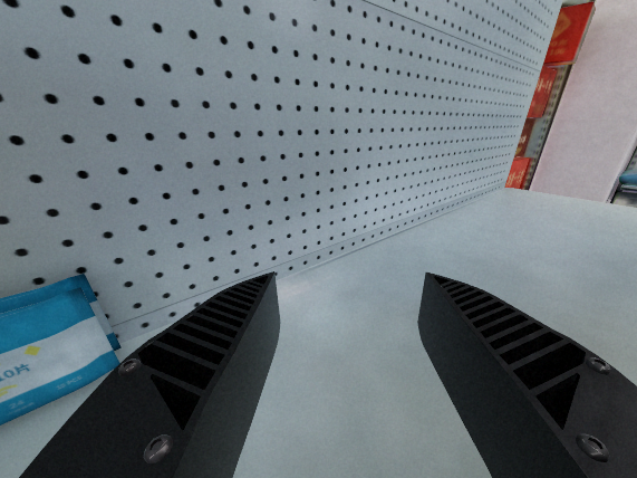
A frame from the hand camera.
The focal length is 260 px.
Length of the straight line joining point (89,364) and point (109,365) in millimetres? ~16 mm
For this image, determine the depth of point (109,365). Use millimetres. ~219 mm
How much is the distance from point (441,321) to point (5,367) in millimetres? ~268 mm
